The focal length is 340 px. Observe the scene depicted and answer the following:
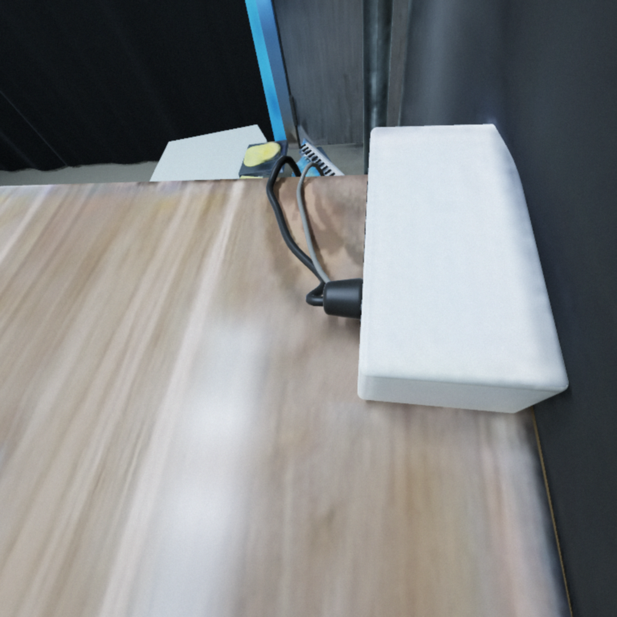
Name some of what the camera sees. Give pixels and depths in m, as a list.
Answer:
- white power strip (460,262): 0.138 m

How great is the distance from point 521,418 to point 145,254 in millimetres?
237

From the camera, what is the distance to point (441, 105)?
23.9cm

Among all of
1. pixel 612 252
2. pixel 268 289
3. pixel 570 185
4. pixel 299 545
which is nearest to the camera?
pixel 612 252

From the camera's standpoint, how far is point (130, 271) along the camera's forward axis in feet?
0.737

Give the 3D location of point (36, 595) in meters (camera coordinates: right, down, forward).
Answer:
(-0.117, 0.124, 0.146)

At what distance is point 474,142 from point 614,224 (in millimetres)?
94

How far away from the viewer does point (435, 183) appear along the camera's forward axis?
6.29 inches

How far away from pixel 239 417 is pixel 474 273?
12.6cm

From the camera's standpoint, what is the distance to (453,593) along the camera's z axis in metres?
0.127

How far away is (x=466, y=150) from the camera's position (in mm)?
168

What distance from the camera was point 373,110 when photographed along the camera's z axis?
1.142ft

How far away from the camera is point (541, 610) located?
121 millimetres

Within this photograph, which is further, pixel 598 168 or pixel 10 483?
pixel 10 483

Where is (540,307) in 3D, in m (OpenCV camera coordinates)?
(0.086, 0.000, 0.126)

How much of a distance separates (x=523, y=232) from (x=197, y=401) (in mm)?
172

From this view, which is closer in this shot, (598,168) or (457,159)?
(598,168)

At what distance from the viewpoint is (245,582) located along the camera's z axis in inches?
5.41
